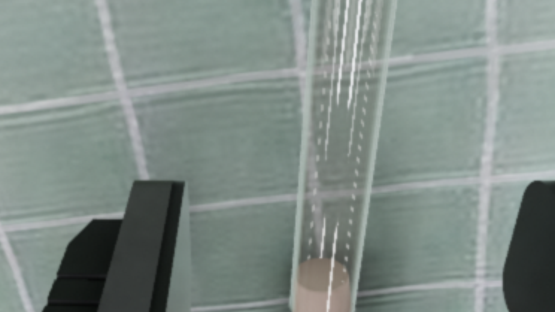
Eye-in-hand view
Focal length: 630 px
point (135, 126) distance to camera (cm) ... 17
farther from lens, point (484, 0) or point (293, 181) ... point (293, 181)
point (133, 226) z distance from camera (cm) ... 7
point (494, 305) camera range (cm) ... 21
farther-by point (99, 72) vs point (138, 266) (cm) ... 10
